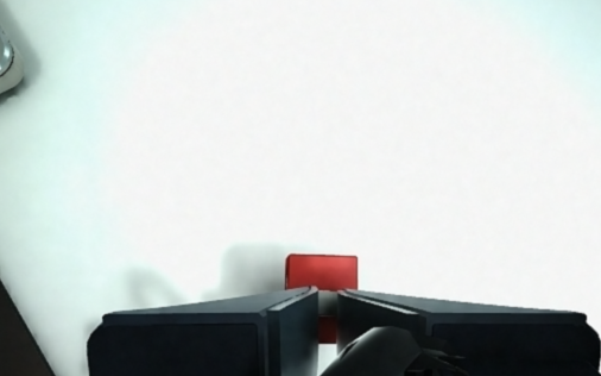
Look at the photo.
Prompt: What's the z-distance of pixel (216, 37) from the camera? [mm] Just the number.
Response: 205

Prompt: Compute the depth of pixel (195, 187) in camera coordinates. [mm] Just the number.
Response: 191

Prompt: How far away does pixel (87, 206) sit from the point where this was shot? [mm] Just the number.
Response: 184

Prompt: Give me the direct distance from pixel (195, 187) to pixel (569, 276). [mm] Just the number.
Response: 171

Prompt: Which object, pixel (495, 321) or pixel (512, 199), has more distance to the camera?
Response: pixel (512, 199)

